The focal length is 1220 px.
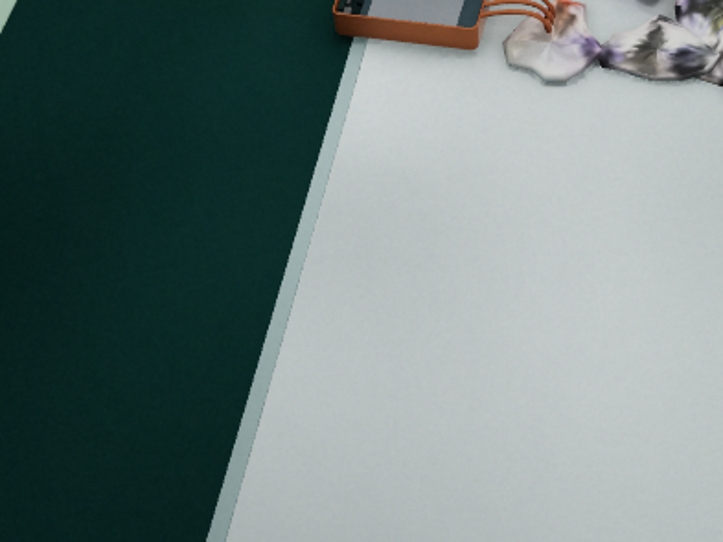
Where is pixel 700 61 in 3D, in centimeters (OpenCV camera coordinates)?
(32.2, -20.0, 117.0)

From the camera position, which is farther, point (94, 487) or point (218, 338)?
point (218, 338)

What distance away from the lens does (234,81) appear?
123.2cm

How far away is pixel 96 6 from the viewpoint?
1.314m

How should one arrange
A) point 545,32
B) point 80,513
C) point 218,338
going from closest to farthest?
point 80,513, point 218,338, point 545,32

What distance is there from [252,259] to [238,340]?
0.085m

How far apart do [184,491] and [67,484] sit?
0.101 metres

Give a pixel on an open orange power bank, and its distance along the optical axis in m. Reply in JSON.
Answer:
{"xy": [414, 19], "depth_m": 1.210}

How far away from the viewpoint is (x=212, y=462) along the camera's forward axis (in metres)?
1.002

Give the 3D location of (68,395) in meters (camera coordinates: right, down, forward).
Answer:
(-0.253, 0.108, 1.050)

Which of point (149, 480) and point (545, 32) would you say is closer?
point (149, 480)

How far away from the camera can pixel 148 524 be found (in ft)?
3.207

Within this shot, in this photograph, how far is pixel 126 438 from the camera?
102.2 cm

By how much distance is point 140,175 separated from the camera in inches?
46.36

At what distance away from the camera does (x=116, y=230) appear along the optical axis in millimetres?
1144

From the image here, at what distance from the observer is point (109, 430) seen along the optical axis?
102.8 centimetres

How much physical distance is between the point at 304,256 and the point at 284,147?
13.2cm

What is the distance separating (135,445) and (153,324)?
11.8 cm
